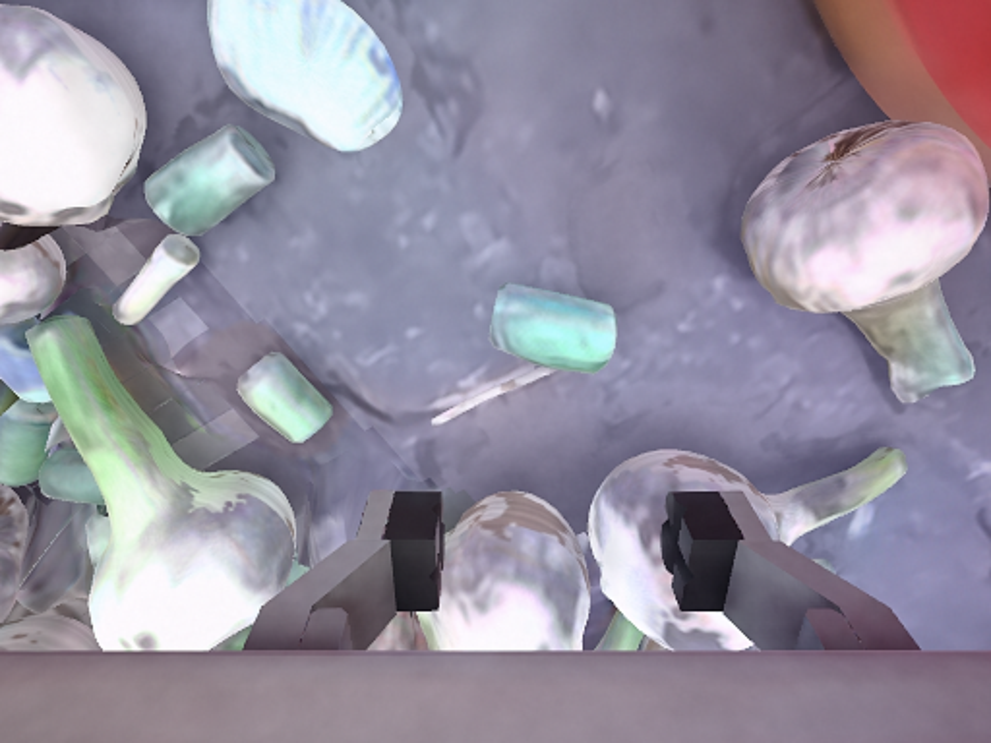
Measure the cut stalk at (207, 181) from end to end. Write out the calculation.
Actual size ~ 3.4 cm
Edges: (159, 218), (259, 143)
Apparent size = sqrt((259 - 159)**2 + (218 - 143)**2) = 125 px
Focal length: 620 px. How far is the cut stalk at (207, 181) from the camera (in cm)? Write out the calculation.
Distance = focal length * actual size / apparent size = 620 * 3.4 / 125 = 16.9 cm
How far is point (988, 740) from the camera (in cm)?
6.8
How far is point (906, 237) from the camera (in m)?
0.135
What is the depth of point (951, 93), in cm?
13.3
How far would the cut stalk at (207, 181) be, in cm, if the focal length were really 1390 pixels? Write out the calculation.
Distance = focal length * actual size / apparent size = 1390 * 3.4 / 125 = 37.8 cm
